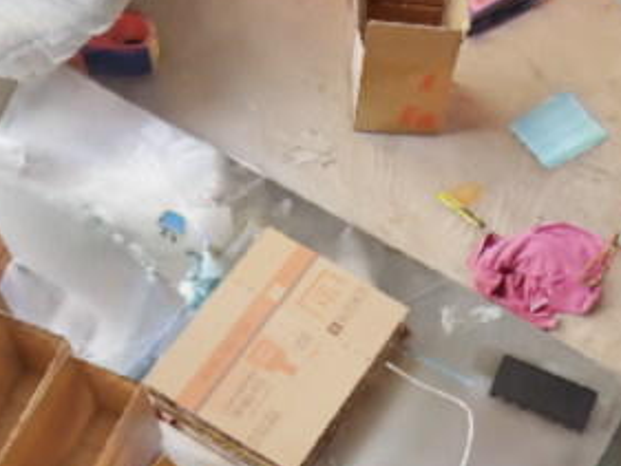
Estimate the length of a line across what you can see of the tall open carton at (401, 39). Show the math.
Real span ≈ 16.7 cm
Opposite edges: (356, 38), (463, 42)
Span in the image = √((463 - 356)² + (42 - 38)²) = 107 px
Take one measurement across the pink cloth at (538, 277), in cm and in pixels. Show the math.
Real span ≈ 20.6 cm
Opposite edges: (475, 277), (596, 277)
Span in the image = 596 - 475 = 121 px
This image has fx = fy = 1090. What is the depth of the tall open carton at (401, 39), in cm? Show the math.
Distance from the camera = focal length × real span / span in the image = 1090 × 16.7 / 107 = 170.1 cm
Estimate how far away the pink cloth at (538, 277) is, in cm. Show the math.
Distance from the camera = focal length × real span / span in the image = 1090 × 20.6 / 121 = 185.6 cm
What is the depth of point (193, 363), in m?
1.562
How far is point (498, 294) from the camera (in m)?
1.805
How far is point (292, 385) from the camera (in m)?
1.567
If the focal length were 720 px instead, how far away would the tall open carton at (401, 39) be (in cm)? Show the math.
Distance from the camera = focal length × real span / span in the image = 720 × 16.7 / 107 = 112.4 cm
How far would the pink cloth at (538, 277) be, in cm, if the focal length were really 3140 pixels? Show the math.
Distance from the camera = focal length × real span / span in the image = 3140 × 20.6 / 121 = 534.6 cm
